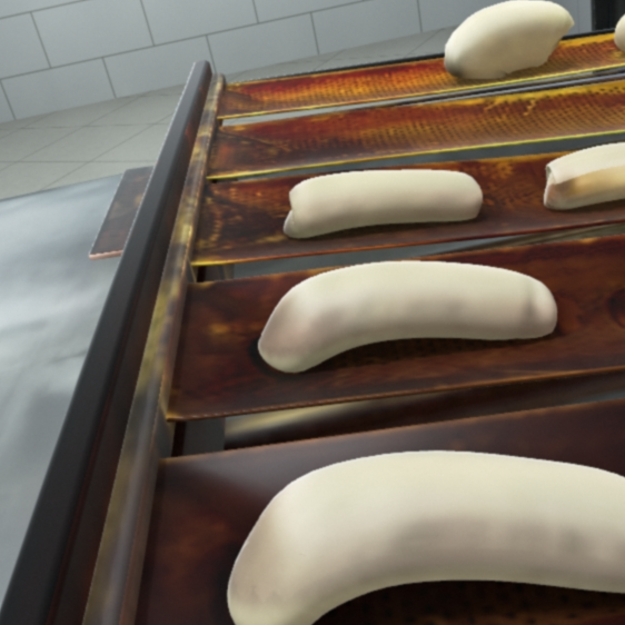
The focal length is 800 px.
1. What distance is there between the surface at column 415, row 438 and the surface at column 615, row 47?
46.0 centimetres
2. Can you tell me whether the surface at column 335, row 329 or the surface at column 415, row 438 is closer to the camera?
the surface at column 415, row 438
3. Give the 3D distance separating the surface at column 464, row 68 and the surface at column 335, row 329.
34.2 centimetres
